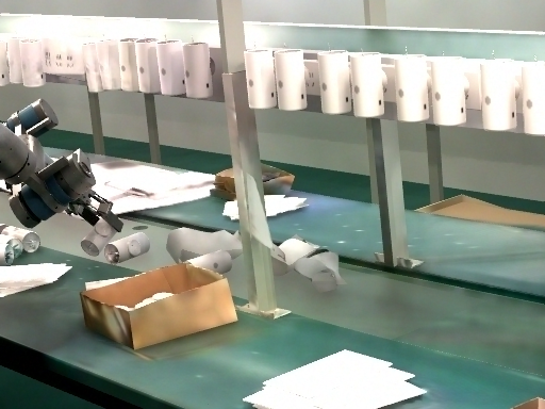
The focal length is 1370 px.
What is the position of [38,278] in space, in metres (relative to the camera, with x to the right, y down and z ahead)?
(-0.446, 0.141, 2.616)

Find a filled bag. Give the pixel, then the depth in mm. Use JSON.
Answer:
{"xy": [317, 272], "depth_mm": 2465}

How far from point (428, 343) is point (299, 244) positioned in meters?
0.525

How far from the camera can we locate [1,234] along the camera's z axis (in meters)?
2.892

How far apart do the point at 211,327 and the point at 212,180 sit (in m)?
1.069

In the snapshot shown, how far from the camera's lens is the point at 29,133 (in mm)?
2557

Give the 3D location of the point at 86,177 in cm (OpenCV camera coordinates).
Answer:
(-31.2, -4.6, 230.0)

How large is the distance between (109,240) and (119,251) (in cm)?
7.9

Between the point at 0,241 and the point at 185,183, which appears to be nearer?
the point at 0,241

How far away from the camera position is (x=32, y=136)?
250.8 cm

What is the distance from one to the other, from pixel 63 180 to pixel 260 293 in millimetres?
386

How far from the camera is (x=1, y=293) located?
102.94 inches

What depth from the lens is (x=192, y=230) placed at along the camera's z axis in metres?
2.712

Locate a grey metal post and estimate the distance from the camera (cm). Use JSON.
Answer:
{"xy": [261, 276], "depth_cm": 234.9}

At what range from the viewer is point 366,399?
6.285 ft

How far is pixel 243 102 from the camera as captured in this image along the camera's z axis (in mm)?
2283

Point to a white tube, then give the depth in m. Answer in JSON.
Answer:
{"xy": [97, 244], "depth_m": 2.814}

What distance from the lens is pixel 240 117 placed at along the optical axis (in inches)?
89.83

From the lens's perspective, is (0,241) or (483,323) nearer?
(483,323)

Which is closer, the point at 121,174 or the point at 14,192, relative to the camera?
the point at 14,192
